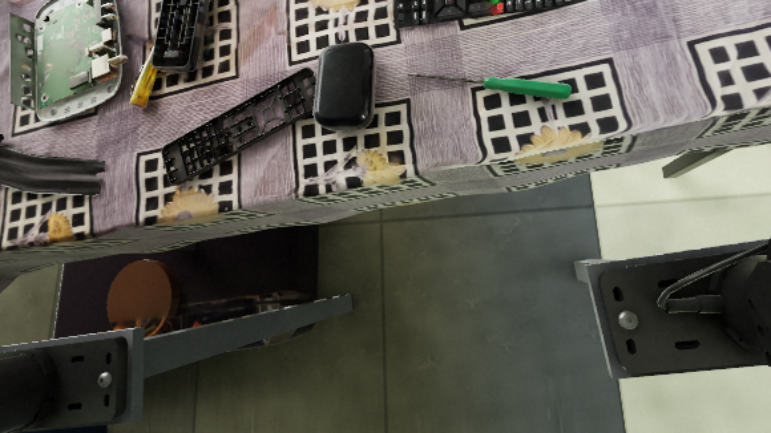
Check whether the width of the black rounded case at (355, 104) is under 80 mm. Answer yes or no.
yes

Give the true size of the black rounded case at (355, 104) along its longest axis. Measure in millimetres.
84

